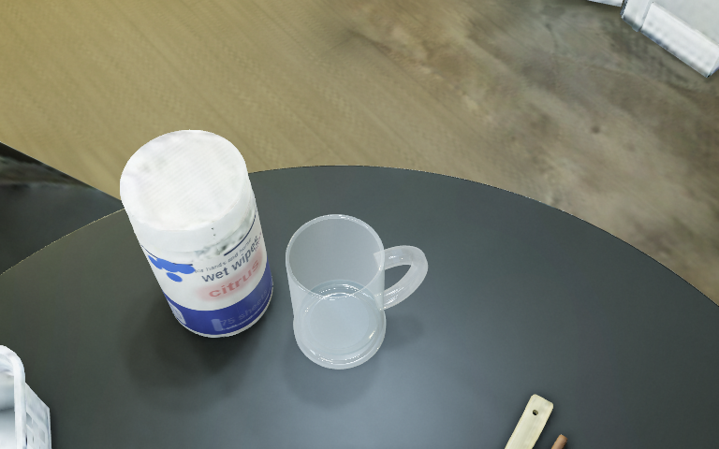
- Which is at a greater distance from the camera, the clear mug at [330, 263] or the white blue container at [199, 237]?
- the clear mug
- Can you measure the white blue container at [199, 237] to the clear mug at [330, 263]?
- 177 millimetres
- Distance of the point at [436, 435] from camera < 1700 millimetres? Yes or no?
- yes
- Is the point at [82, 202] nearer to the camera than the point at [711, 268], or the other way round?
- the point at [82, 202]
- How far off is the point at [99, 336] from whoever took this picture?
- 799 millimetres
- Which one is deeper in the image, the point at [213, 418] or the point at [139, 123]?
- the point at [139, 123]
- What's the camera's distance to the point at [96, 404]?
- 759 millimetres
